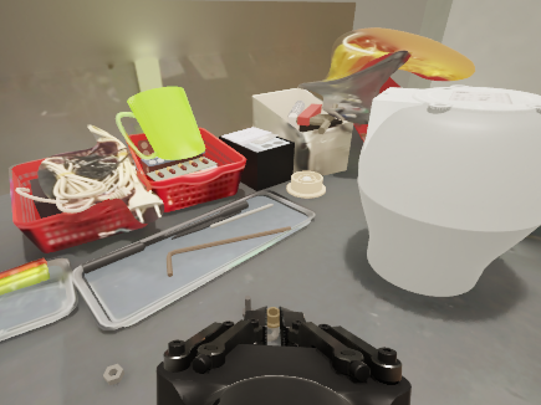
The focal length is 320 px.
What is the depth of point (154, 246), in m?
0.340
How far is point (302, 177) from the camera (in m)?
0.440
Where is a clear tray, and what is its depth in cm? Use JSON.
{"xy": [34, 298], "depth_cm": 28.2}
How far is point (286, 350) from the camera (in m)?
0.139
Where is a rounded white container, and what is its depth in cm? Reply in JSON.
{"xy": [481, 186], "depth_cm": 19.2}
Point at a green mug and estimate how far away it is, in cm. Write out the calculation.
Pixel: (173, 136)
Edge pixels: (125, 139), (192, 115)
Apparent span = √((192 − 125)² + (139 − 115)²) = 71 px
Physical span ≈ 10.0 cm
Depth = focal length × physical span ÷ apparent span = 320 × 10.0 ÷ 71 = 45.1 cm
